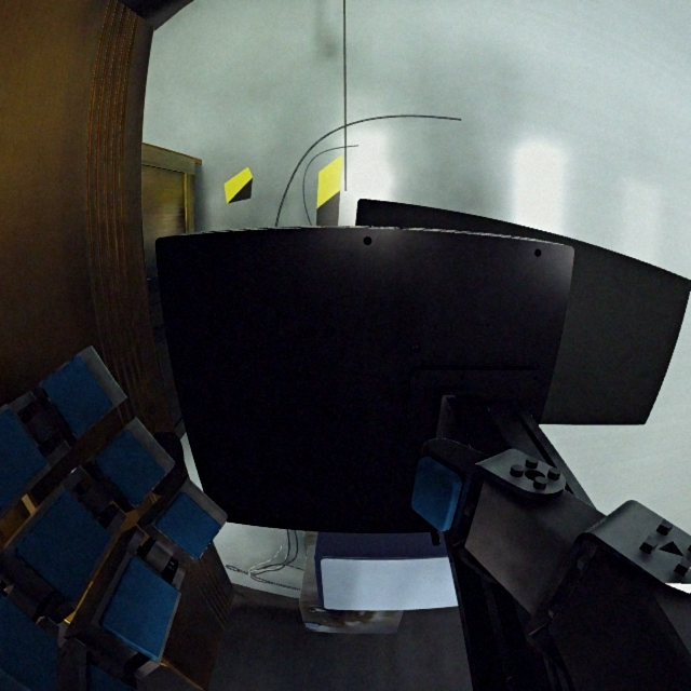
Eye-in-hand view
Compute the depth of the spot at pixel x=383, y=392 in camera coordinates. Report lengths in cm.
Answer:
47 cm.
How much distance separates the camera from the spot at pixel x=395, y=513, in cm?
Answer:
55 cm.
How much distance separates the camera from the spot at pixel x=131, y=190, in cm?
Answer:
18 cm.
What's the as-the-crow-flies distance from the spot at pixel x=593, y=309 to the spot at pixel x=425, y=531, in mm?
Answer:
710 mm.
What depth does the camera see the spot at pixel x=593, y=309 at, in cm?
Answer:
77 cm.
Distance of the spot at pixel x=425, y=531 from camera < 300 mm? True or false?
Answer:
False.
